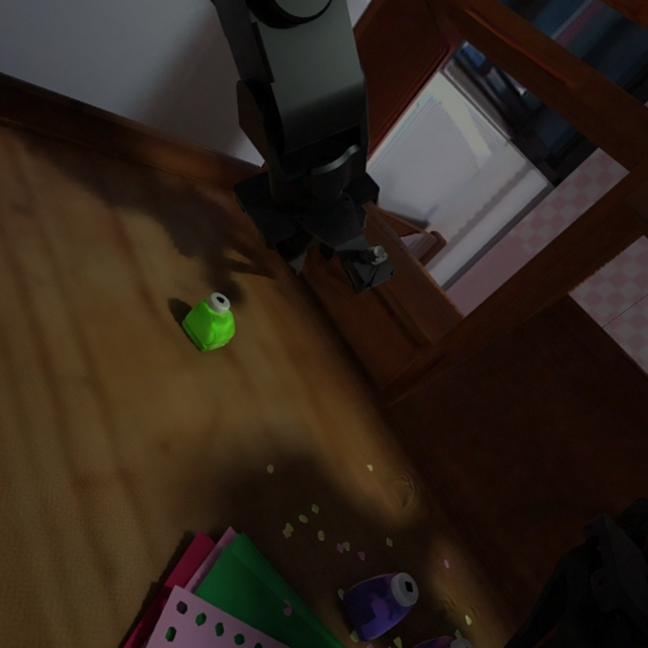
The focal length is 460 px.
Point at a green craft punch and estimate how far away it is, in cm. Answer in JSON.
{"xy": [214, 309], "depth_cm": 31.4}
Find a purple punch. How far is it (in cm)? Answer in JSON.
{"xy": [371, 618], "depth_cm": 24.1}
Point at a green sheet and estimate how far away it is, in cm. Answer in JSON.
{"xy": [258, 604], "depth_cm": 21.6}
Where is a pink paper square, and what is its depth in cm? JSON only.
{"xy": [183, 629], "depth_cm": 18.8}
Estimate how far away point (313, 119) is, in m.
0.274
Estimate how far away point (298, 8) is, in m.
0.235
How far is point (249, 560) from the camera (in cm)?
22.6
